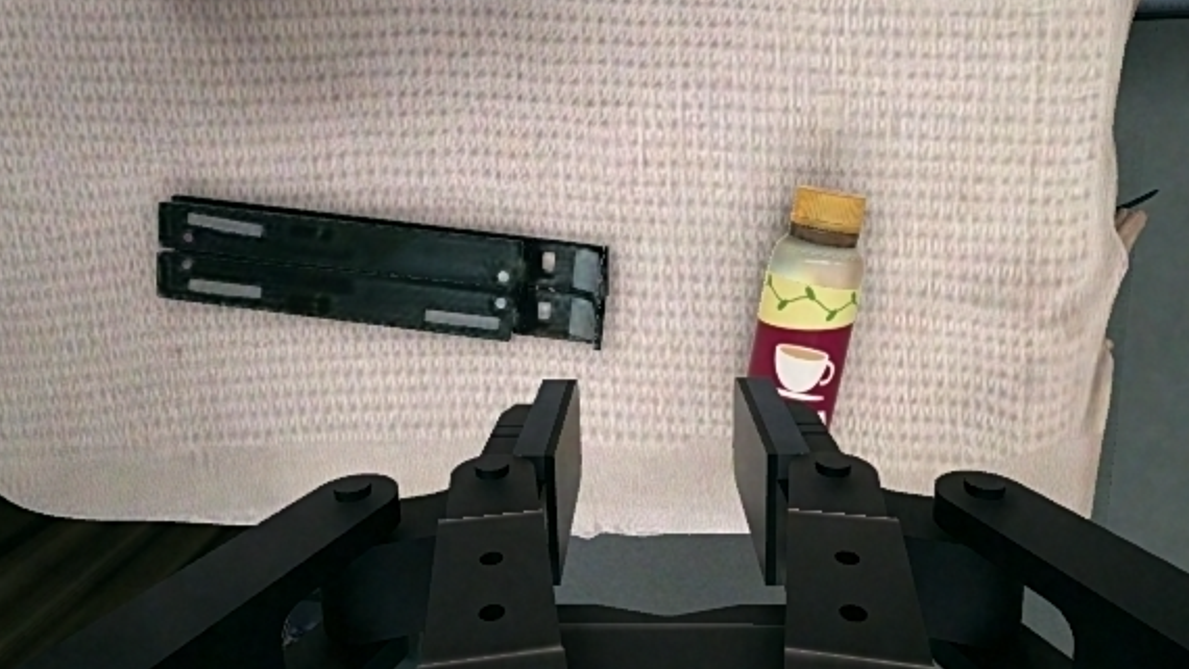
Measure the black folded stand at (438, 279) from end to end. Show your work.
Physical size ≈ 27.1 cm
Opposite edges: (160, 246), (606, 299)
Size in the image = √((606 − 160)² + (299 − 246)²) = 449 px
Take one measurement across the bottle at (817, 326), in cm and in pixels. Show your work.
Physical size ≈ 5.2 cm
Opposite edges: (757, 312), (850, 334)
Size in the image = √((850 − 757)² + (334 − 312)²) = 96 px
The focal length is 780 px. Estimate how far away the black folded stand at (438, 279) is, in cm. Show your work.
Depth = focal length × physical size ÷ size in the image = 780 × 27.1 ÷ 449 = 47.1 cm
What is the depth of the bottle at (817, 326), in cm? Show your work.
Depth = focal length × physical size ÷ size in the image = 780 × 5.2 ÷ 96 = 42.2 cm
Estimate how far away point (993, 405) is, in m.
0.486
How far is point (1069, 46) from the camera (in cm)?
44.3
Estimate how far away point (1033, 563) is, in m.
0.089
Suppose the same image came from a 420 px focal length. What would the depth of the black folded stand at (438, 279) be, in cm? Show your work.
Depth = focal length × physical size ÷ size in the image = 420 × 27.1 ÷ 449 = 25.3 cm
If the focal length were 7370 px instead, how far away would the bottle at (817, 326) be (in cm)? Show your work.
Depth = focal length × physical size ÷ size in the image = 7370 × 5.2 ÷ 96 = 399.2 cm
